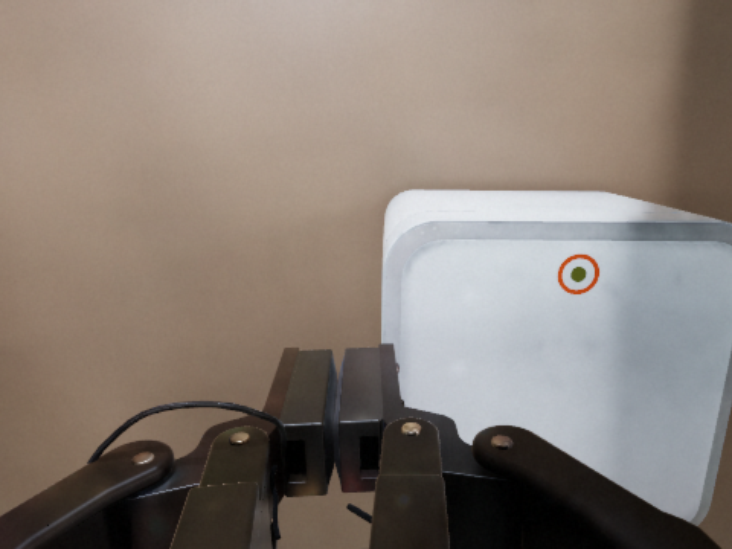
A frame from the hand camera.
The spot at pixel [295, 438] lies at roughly 5 inches from the camera.
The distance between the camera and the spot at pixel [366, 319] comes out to 14 inches.
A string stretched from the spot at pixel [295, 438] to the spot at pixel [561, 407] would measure 5 inches.
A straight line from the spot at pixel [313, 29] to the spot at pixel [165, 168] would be 4 inches long.
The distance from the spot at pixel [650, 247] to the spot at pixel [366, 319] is 7 inches.
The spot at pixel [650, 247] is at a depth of 8 inches.
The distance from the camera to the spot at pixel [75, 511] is 4 inches.
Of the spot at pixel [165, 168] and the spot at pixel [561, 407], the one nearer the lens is the spot at pixel [561, 407].
